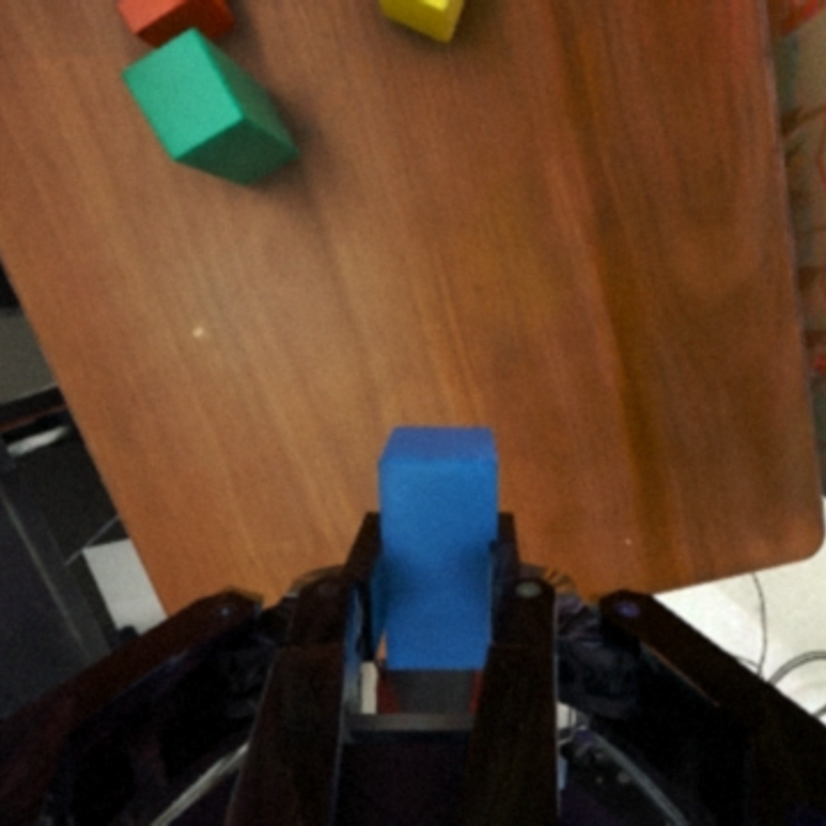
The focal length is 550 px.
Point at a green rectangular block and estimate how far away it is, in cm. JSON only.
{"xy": [214, 129], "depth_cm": 17.5}
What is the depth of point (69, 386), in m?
0.258
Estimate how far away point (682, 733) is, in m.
0.091
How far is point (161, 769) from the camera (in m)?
0.094
